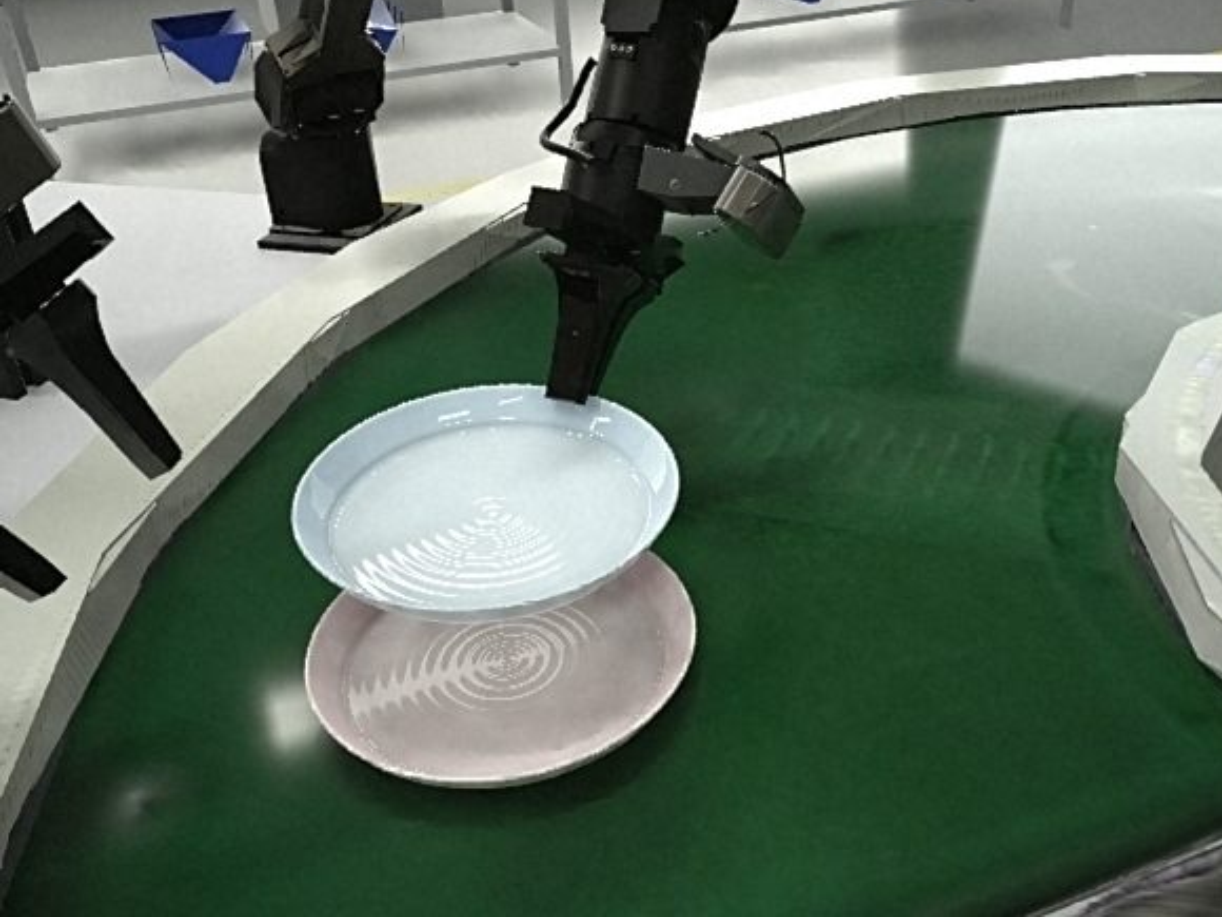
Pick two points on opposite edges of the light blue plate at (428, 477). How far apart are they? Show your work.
Actual span ≈ 17.8 cm
Opposite edges: (293, 504), (676, 504)
Apparent span = 676 − 293 = 383 px
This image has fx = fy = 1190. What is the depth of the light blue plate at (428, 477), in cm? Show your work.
Distance = focal length × actual span ÷ apparent span = 1190 × 17.8 ÷ 383 = 55.3 cm
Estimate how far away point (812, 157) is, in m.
1.19
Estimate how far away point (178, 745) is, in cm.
53.1
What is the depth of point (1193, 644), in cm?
55.2
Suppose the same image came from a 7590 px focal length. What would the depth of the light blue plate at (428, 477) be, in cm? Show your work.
Distance = focal length × actual span ÷ apparent span = 7590 × 17.8 ÷ 383 = 352.7 cm
